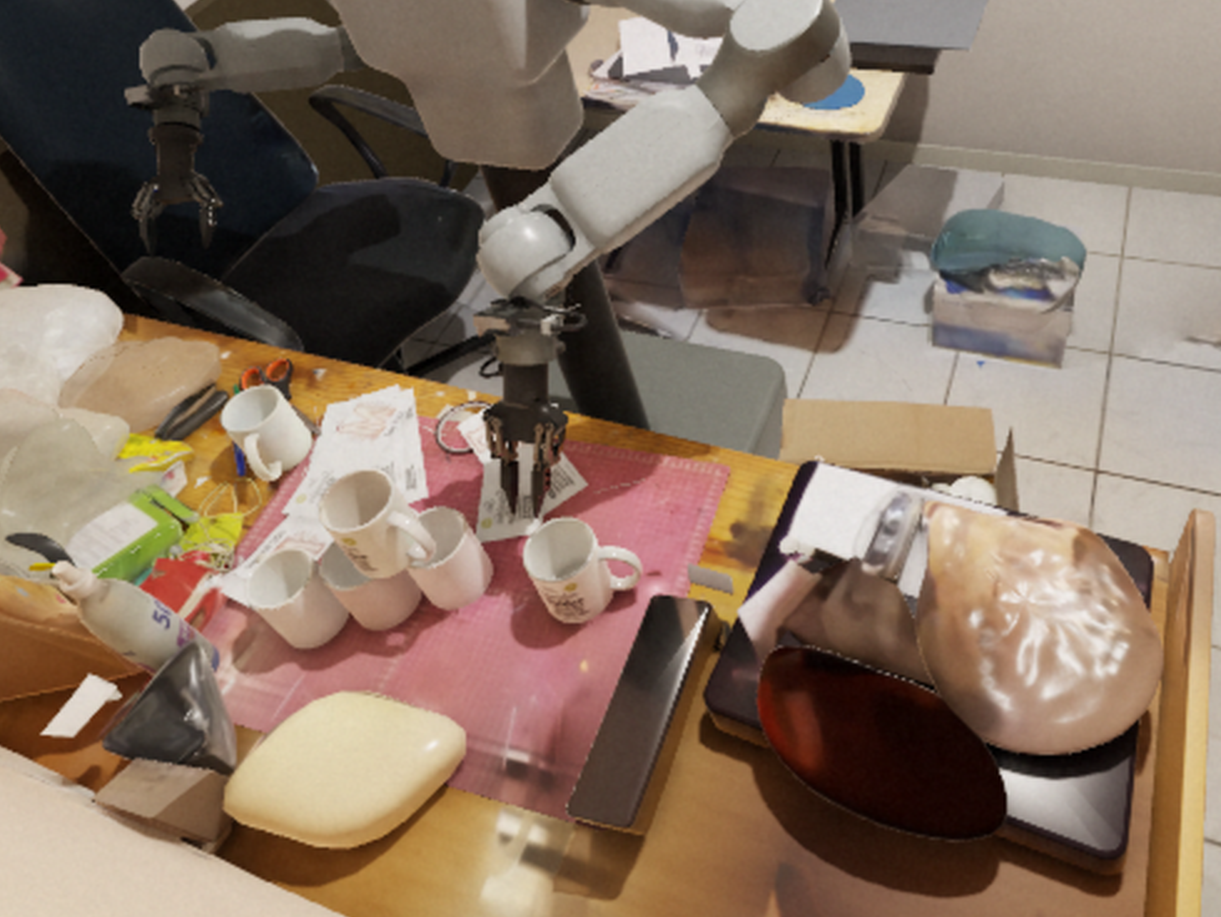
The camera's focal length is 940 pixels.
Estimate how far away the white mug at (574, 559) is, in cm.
108.9
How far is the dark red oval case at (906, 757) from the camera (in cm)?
85.1
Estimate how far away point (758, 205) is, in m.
2.479
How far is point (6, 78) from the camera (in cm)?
167.1
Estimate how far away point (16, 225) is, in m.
1.814
